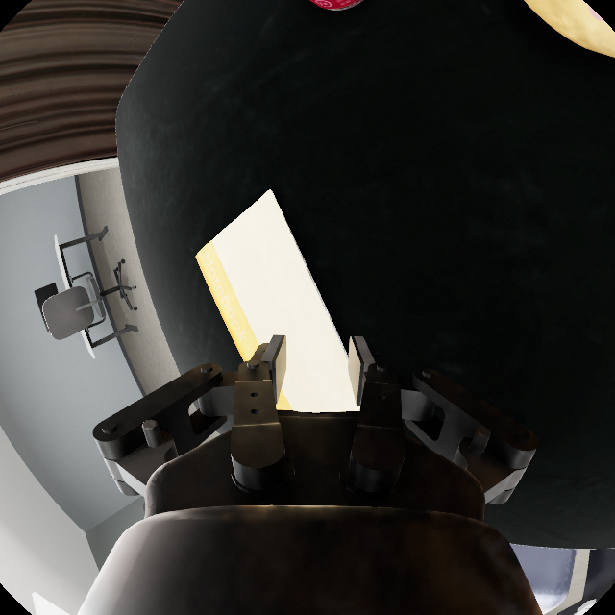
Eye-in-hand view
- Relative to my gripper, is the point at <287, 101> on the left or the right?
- It's left for the point at <287, 101>.
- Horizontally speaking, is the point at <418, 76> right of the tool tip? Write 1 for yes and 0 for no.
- 1
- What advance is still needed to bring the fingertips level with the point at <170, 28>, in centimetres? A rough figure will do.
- Around 15 cm to go.
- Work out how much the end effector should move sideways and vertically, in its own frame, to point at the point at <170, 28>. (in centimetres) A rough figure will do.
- The gripper should go 19 cm left and 37 cm up.
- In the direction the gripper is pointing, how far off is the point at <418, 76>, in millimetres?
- Around 13 mm to go.
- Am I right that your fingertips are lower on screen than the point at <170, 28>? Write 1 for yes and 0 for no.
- 1.
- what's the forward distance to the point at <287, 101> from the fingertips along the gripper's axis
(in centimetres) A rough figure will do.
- That'd be 7 cm.
